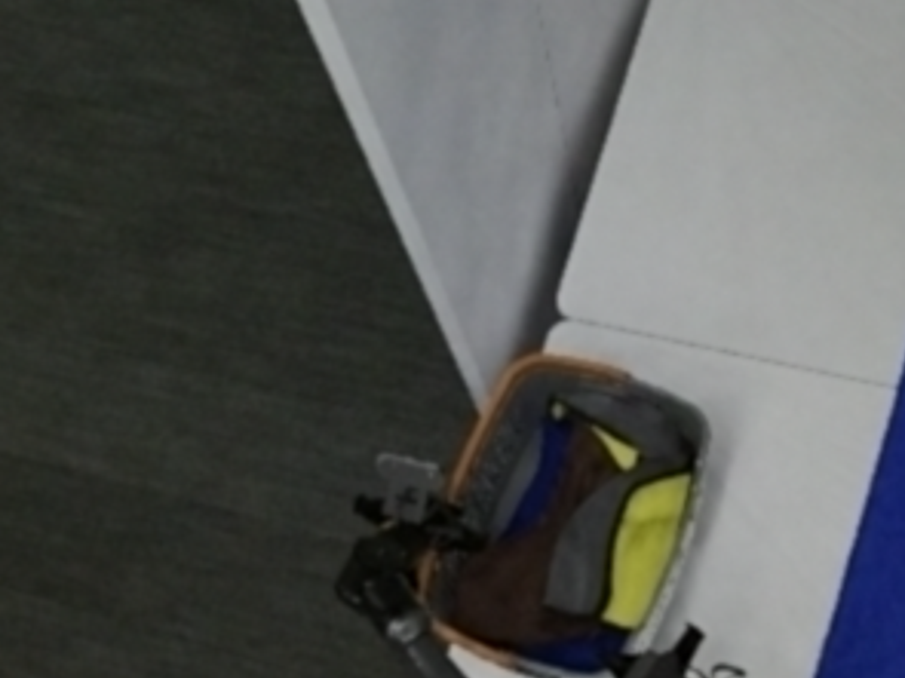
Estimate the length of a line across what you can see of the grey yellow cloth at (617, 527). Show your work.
Physical size ~ 28.6 cm
Edges: (616, 631), (620, 396)
Size in pixels = sqrt((620 - 616)**2 + (631 - 396)**2) = 235 px
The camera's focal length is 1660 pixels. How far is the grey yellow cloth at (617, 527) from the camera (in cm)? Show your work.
Depth = focal length * physical size / size in pixels = 1660 * 28.6 / 235 = 202.0 cm
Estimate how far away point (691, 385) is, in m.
2.163
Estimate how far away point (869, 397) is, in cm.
210.2
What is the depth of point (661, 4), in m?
2.331
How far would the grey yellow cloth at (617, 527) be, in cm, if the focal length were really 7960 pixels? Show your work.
Depth = focal length * physical size / size in pixels = 7960 * 28.6 / 235 = 968.7 cm
